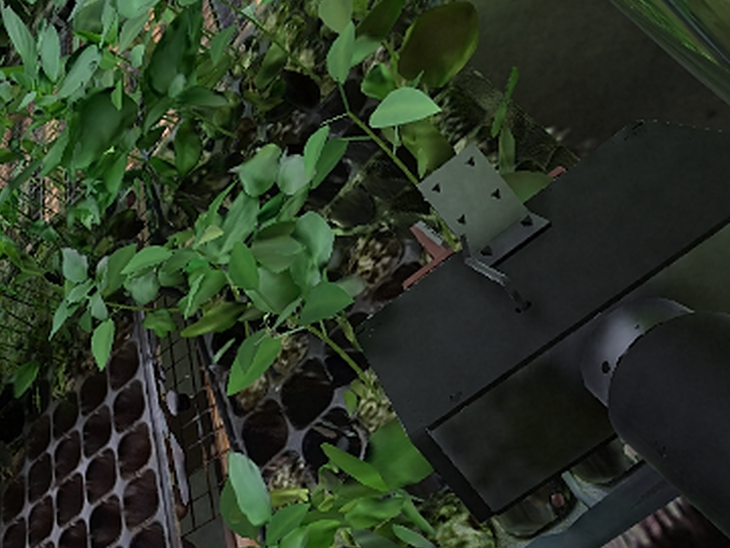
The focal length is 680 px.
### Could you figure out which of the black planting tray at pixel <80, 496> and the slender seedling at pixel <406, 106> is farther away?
black planting tray

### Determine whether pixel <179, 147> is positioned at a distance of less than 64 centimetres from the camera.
yes

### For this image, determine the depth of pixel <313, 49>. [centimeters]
55.6

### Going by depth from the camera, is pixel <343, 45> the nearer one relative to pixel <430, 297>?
no

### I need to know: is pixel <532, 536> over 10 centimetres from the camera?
yes

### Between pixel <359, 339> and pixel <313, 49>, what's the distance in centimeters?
34.7

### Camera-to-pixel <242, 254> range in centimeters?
31.5

